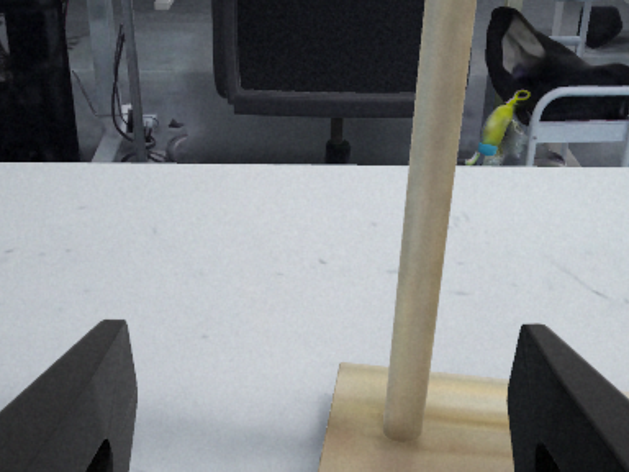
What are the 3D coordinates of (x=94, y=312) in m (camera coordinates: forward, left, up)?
(0.434, 0.110, -0.038)

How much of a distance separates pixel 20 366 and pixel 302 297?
0.141 metres

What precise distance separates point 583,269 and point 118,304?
0.254 metres

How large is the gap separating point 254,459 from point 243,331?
0.090 meters

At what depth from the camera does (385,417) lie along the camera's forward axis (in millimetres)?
324

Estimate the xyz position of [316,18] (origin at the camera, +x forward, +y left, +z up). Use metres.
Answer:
(1.611, -0.005, 0.407)

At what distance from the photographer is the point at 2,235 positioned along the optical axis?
1.658 feet

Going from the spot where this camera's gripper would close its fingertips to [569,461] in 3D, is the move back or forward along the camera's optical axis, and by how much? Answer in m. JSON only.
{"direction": "back", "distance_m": 0.024}

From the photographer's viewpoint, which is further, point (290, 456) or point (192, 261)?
point (192, 261)

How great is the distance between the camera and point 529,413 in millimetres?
103

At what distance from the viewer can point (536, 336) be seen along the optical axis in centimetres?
10.2

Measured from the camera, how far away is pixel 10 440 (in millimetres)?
78

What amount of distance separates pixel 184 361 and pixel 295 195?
0.187 m

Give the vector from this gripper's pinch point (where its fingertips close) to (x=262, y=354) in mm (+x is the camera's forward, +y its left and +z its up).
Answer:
(291, 25, -40)

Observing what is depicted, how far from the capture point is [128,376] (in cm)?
10.9

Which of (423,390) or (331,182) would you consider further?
(331,182)

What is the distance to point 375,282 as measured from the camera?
0.462 m

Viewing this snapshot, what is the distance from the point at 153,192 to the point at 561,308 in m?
0.269

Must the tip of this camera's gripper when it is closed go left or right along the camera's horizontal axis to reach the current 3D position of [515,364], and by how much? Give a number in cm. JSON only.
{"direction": "right", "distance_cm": 2.5}

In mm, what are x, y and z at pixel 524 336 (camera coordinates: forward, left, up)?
(106, -26, -13)

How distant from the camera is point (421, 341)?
30.4 centimetres

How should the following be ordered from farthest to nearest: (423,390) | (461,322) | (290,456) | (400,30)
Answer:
(400,30)
(461,322)
(290,456)
(423,390)

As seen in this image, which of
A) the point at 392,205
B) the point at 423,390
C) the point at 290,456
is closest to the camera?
the point at 423,390

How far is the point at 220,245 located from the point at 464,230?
0.482ft

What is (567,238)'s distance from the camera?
0.511 meters

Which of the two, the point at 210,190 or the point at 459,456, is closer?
the point at 459,456

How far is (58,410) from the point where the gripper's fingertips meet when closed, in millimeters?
39
